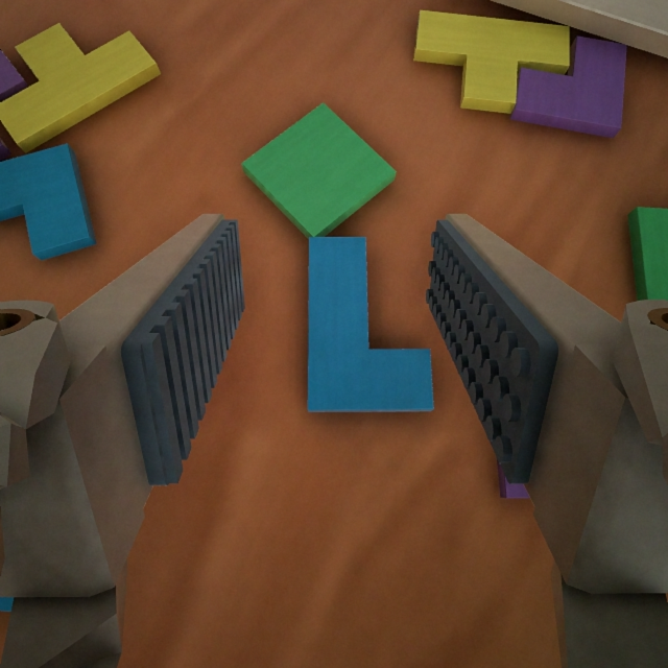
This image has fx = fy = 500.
Lining the jaws up with the purple block @ x=568, y=105 requires a translation of 66 mm to the right and 28 mm up.
Measured in the wrist cam image, the green square block @ x=321, y=167's vertical distance from the end effector's aim line is 13 mm up.
Compared with the fingertips, the green square block @ x=321, y=167 sits off to the side by 3 mm to the left.
To line the gripper up with the spot at pixel x=399, y=53, it needs to move 20 mm to the right.
